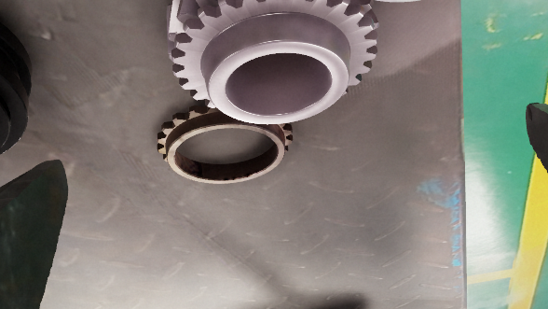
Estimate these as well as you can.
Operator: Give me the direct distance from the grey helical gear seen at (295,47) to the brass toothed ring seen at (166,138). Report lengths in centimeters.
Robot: Looks like 9.2 cm.
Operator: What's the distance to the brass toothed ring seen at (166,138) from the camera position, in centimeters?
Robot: About 25.7 cm.
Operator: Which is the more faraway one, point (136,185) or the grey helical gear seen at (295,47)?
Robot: That's point (136,185).
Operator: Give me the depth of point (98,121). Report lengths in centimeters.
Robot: Point (98,121) sits about 24.9 cm away.
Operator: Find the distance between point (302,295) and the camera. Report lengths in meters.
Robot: Somewhere near 0.431 m.
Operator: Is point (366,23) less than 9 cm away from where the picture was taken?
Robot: no
